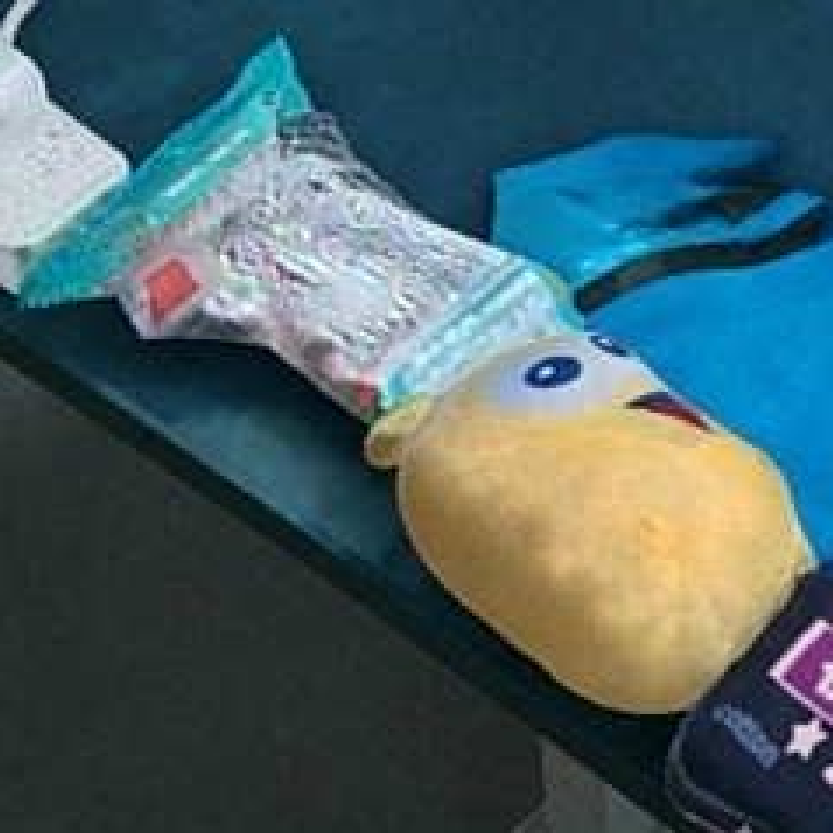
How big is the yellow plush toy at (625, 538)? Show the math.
Physical size ≈ 15.2 cm
Edge pixels: (444, 392), (752, 641)
Apparent size = √((752 − 444)² + (641 − 392)²) = 396 px
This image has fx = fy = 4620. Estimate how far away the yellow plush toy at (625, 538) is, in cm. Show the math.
Depth = focal length × physical size ÷ apparent size = 4620 × 15.2 ÷ 396 = 177.3 cm
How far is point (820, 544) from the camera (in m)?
1.775
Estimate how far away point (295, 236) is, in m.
1.840
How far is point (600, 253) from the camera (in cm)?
186.3
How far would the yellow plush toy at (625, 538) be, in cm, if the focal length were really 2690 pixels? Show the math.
Depth = focal length × physical size ÷ apparent size = 2690 × 15.2 ÷ 396 = 103.3 cm
